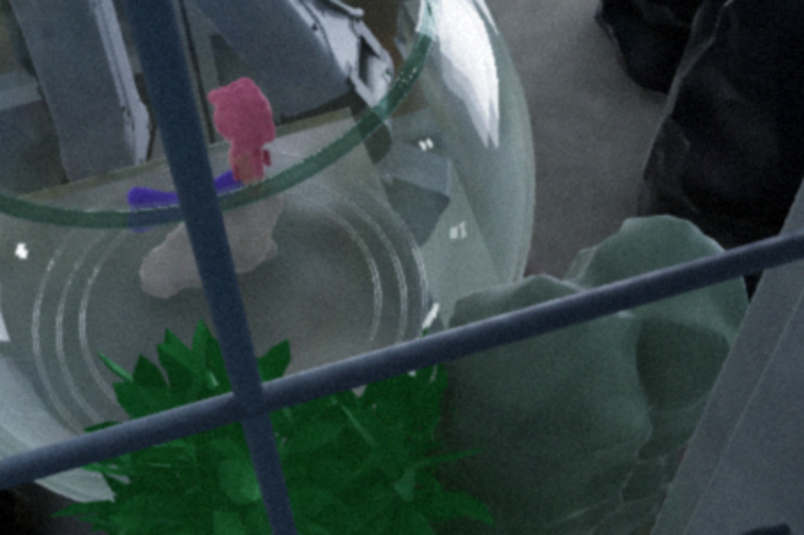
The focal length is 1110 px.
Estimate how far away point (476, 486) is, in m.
0.246
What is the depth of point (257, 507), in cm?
22.1
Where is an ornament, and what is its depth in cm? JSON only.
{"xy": [244, 119], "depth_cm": 37.1}
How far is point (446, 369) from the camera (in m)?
0.235
